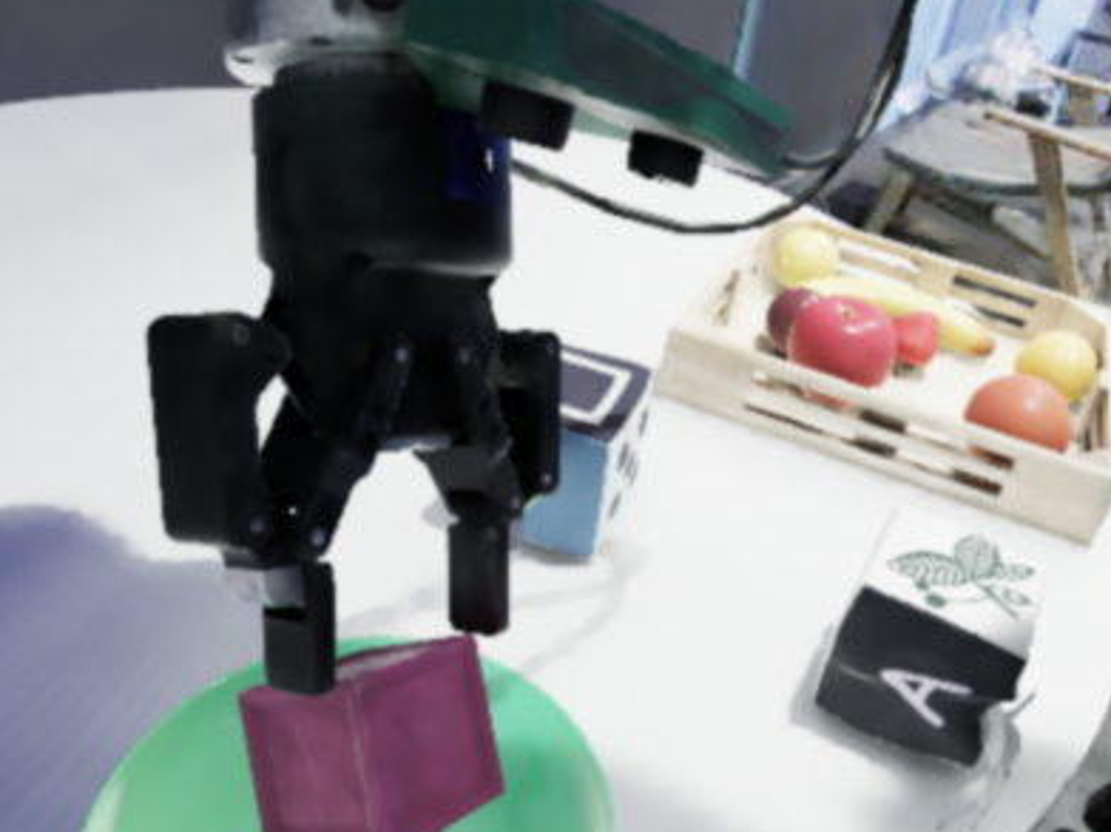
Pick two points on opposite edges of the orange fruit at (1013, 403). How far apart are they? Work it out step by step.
Real span ≈ 6.4 cm
Endpoints: (976, 391), (1073, 424)
Span in pixels = √((1073 − 976)² + (424 − 391)²) = 102 px
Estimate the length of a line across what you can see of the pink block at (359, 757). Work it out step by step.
Real span ≈ 7.4 cm
Endpoints: (252, 777), (494, 733)
Span in pixels = √((494 − 252)² + (777 − 733)²) = 246 px
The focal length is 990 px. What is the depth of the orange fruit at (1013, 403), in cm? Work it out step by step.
Distance = focal length × real span ÷ span in pixels = 990 × 6.4 ÷ 102 = 62.1 cm
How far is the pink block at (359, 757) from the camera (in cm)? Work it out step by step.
Distance = focal length × real span ÷ span in pixels = 990 × 7.4 ÷ 246 = 29.8 cm
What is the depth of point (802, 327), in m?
0.675
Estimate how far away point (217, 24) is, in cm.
120.9
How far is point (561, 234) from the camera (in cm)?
87.7
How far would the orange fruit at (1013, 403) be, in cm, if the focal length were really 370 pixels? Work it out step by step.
Distance = focal length × real span ÷ span in pixels = 370 × 6.4 ÷ 102 = 23.2 cm
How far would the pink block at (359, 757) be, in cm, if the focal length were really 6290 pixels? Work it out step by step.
Distance = focal length × real span ÷ span in pixels = 6290 × 7.4 ÷ 246 = 189.2 cm
